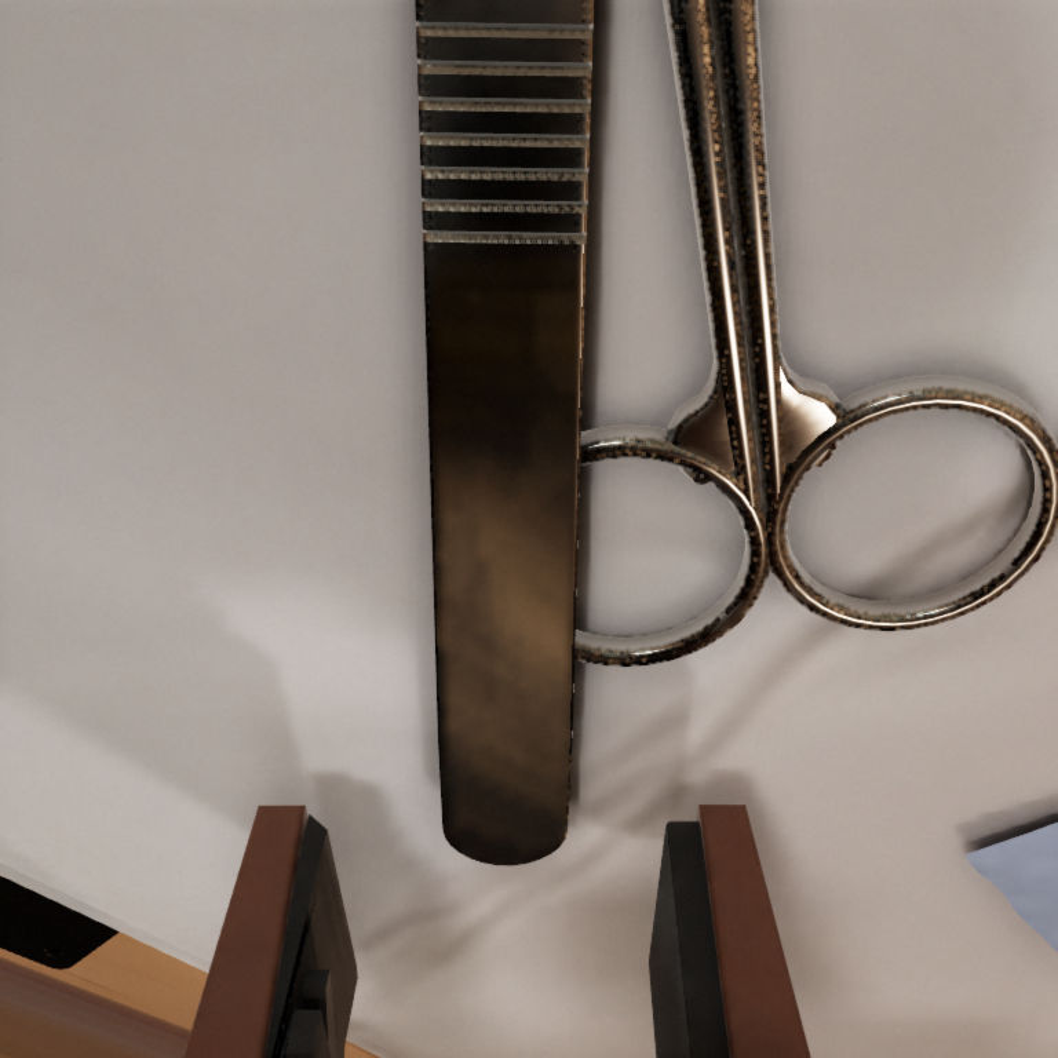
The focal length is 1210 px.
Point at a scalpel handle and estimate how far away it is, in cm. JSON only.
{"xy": [503, 515], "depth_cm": 9.3}
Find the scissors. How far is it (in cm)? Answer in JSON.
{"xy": [706, 51], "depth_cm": 7.3}
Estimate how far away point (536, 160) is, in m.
0.074
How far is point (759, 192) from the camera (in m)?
0.079
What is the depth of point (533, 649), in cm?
10.3
